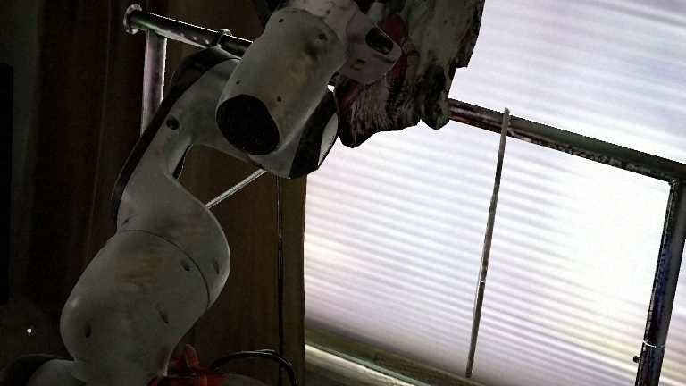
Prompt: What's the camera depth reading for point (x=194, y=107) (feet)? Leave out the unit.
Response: 5.5

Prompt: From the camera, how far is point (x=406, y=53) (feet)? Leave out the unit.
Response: 6.0

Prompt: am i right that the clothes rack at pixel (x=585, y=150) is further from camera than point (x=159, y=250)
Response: Yes.

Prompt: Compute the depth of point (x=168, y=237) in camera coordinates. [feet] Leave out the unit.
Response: 4.9

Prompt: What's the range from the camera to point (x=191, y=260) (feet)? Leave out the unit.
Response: 4.9

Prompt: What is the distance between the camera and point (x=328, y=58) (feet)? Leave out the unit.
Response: 5.4

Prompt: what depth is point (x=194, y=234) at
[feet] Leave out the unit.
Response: 5.0

